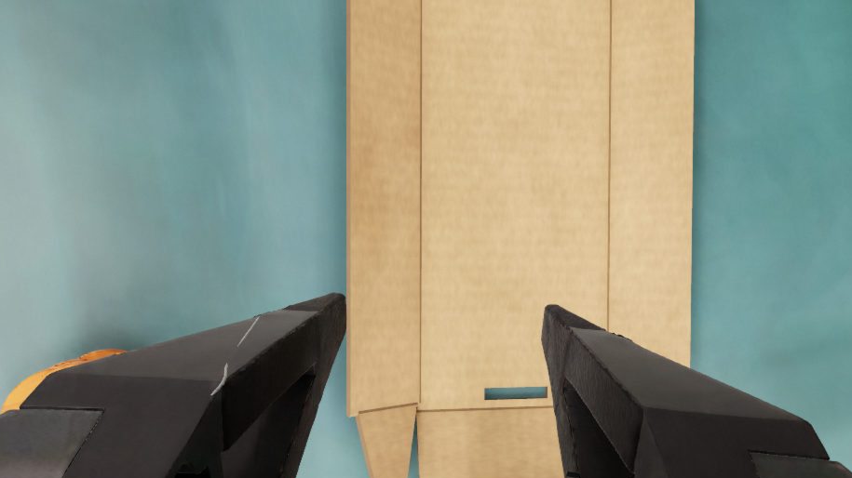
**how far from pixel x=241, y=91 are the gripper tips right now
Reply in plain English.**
Something like 13.0 cm.

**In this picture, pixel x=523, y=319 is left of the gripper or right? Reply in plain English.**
Right, as far as I can tell.

